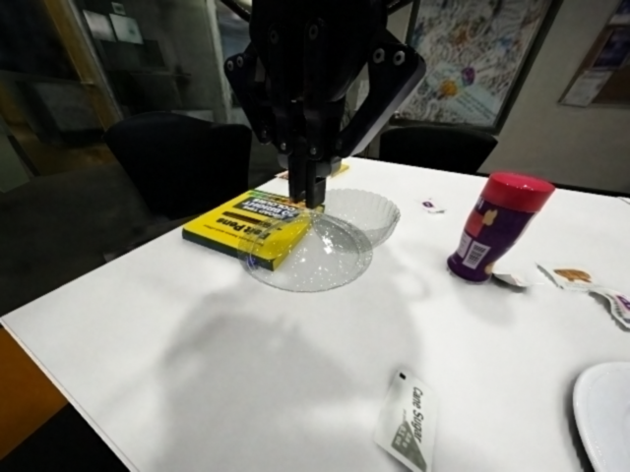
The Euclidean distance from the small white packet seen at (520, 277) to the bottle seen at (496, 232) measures 0.103 metres.
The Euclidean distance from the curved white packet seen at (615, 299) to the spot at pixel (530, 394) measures 0.179 metres.
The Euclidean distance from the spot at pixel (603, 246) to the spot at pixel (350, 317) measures 0.435 metres.
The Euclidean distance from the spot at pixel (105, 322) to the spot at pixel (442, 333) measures 0.319 metres.
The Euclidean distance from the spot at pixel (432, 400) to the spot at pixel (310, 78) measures 0.230 metres.
